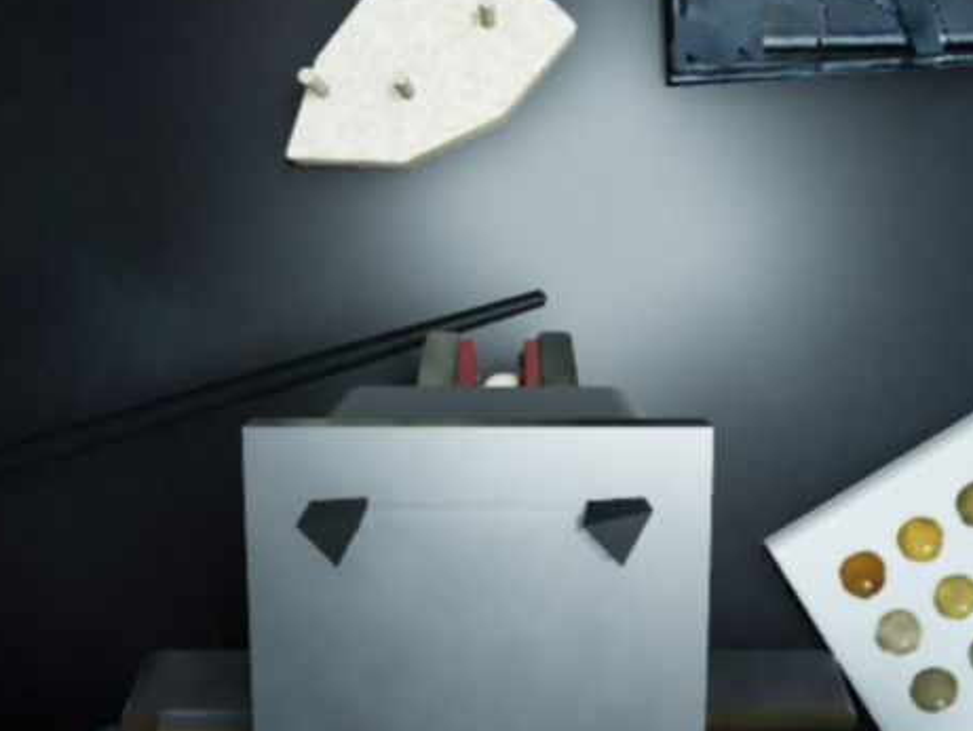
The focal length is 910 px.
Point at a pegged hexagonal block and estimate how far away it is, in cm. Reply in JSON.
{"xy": [450, 81], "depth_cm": 18.1}
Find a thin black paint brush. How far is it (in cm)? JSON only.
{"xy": [55, 440], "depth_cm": 18.8}
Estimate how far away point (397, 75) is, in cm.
16.6
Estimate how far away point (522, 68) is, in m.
0.181
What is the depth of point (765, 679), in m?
0.081
